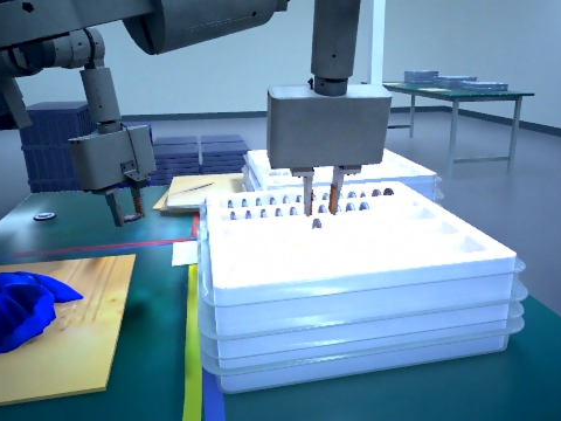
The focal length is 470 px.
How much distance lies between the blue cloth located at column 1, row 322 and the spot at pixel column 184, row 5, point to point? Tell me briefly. About 45.4 centimeters, straight-line.
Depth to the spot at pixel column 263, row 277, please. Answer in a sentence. It's roughly 46.7 centimeters from the lens.
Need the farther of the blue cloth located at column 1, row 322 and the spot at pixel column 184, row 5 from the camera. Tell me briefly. Looks like the blue cloth located at column 1, row 322.
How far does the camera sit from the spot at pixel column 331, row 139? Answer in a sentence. The spot at pixel column 331, row 139 sits about 53.0 centimeters away.
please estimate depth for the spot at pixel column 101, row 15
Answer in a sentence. I'd estimate 28.1 centimeters.
